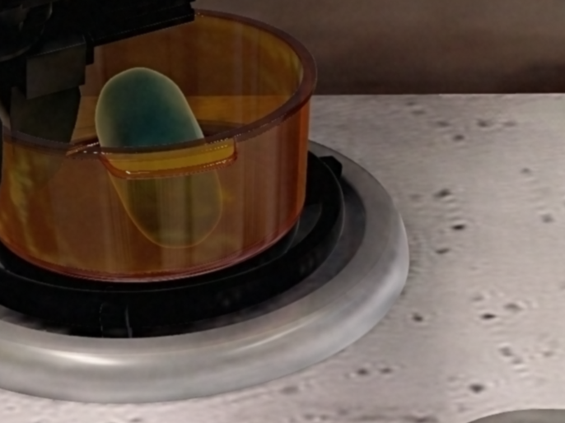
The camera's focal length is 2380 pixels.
Operator: Work out how far point [118, 113] is from the camera's viewpoint. A rough figure will do.
Robot: 59 cm
Operator: camera to point [348, 29] longer than camera to point [507, 326]?
Robot: yes
Operator: How far off is point [166, 6] from whoever took this picture? A rough figure will do.
Robot: 56 cm
Operator: Tell me the distance between the camera and point [456, 227]. A rough figure will do.
Robot: 64 cm
Operator: Give the depth of point [342, 13] relative to the camera. A rough figure will do.
Robot: 70 cm
Operator: Point [41, 312] is how far from the camera? A rough figure will do.
Robot: 58 cm
Operator: Now find how far point [348, 29] is from point [118, 113]. A rough figure will do.
Robot: 13 cm
